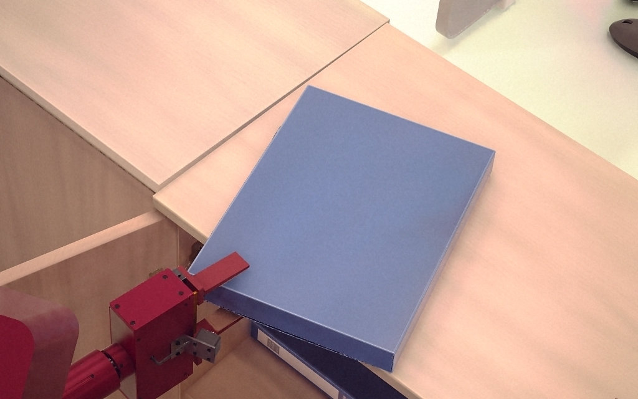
Let me know whether the point at (435, 26) is farther from the camera than 5 metres. Answer: No.
Are the camera and the point at (566, 198) separated by more than 0.97 metres? Answer: Yes.
what is distance of the blue folder at (354, 184) to the camera
In meters, please. Tell me briefly. Answer: About 1.6 metres from the camera.
What distance is there between the point at (566, 198) and the point at (250, 158), in meters? Tell me briefly. Answer: My estimate is 0.4 metres.
